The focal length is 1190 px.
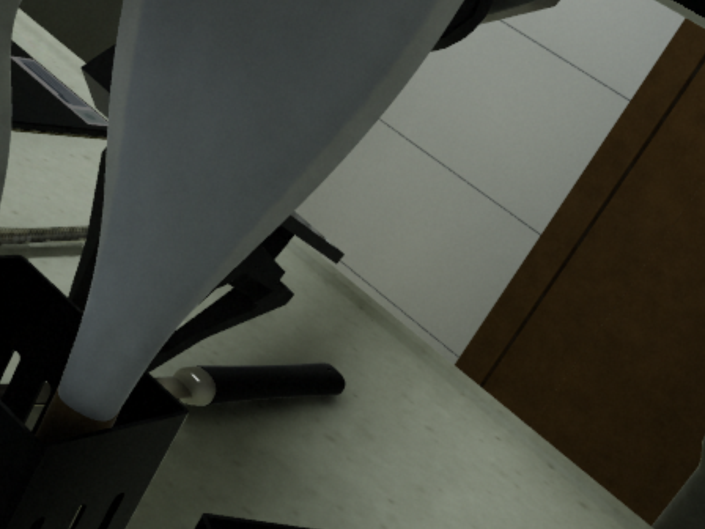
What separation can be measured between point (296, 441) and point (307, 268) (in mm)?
258

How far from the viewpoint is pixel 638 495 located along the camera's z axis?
225.8 cm

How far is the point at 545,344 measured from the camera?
92.46 inches

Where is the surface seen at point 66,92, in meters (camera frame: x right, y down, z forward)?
(-0.226, -0.137, 0.927)

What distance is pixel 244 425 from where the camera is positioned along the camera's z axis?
63.1cm

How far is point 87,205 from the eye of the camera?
77.4 cm

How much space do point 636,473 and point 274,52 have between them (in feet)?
6.94

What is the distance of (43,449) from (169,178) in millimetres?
74

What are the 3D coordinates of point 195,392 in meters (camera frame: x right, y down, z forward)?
(-0.079, 0.065, 0.602)

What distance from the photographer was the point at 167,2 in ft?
0.84

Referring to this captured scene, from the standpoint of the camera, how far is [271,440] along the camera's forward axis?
0.63 m

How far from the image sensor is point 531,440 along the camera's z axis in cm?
81.9

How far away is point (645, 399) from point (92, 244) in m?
1.84

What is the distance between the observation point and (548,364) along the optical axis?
234.6 centimetres

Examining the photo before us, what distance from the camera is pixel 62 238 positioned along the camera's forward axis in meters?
0.68

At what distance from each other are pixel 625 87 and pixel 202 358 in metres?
1.75

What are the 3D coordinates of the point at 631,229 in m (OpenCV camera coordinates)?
(0.508, -0.065, 2.260)
